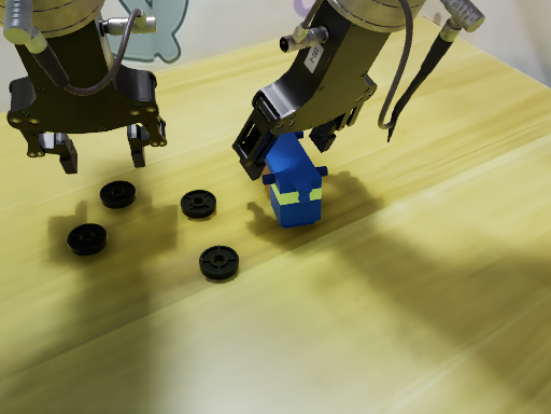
- the black wheel seen at <84, 247> z-depth: 39.8 cm
- viewer distance to the surface at <142, 12>: 29.9 cm
- camera-to-surface at <269, 125> distance: 36.1 cm
